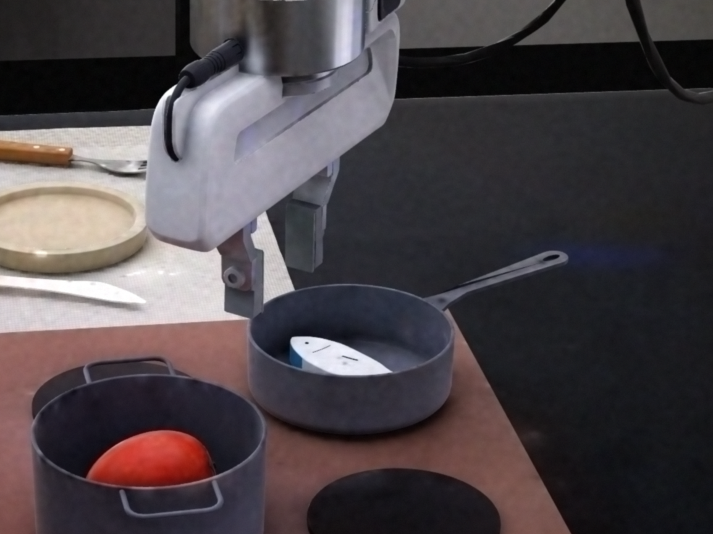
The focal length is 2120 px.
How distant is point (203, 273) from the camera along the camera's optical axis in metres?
1.46

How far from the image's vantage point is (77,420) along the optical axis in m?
1.08

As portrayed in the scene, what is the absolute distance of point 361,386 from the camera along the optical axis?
3.777 ft

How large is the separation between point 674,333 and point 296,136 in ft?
1.38

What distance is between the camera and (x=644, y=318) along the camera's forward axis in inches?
55.89

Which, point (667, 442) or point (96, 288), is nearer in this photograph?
point (667, 442)

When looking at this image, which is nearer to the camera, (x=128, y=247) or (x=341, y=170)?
(x=128, y=247)

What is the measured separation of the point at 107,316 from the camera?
1390 millimetres

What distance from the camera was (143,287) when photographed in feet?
4.70

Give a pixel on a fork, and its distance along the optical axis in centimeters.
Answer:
[131, 166], 161.4 centimeters

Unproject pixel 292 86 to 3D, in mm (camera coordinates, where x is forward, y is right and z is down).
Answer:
(1048, -32, -89)

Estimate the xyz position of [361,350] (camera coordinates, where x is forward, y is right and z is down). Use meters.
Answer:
(1.256, 0.003, 0.049)

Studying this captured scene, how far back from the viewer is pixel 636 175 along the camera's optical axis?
65.10 inches

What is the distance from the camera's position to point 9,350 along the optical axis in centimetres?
125.3

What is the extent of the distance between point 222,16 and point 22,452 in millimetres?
277

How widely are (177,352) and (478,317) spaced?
243 mm

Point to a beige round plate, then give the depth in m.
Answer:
(4, 236), 1.476 m

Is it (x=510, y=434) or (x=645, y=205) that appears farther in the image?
(x=645, y=205)

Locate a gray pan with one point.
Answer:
(348,317)

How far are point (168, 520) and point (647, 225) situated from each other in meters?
0.66
